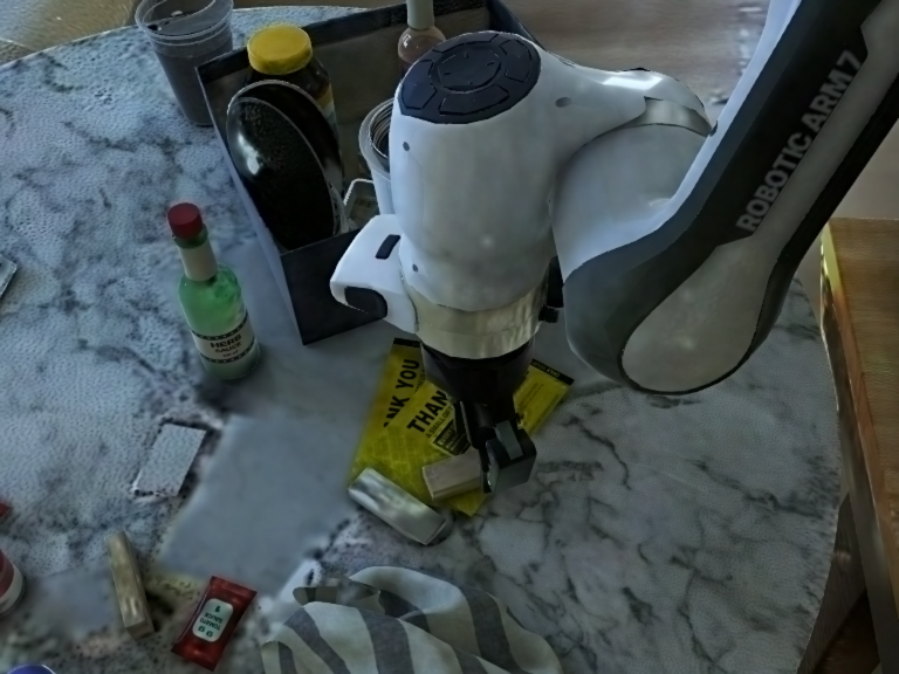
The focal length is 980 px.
- Need the farther of the small red packet at (191, 645) and the green bottle at (228, 351) from the camera.
1. the small red packet
2. the green bottle
- 2.
- Tell me the distance from the viewpoint to the wooden block at (439, 487).
1. 0.740 m
2. 0.366 m
- 1.
- Please, the length of the small red packet at (191, 645)?
1. 0.043 m
2. 0.060 m
- 2.
- Calculate the distance from the small red packet at (191, 645) to the wooden block at (439, 487).
1. 0.354 m
2. 0.208 m
- 2.
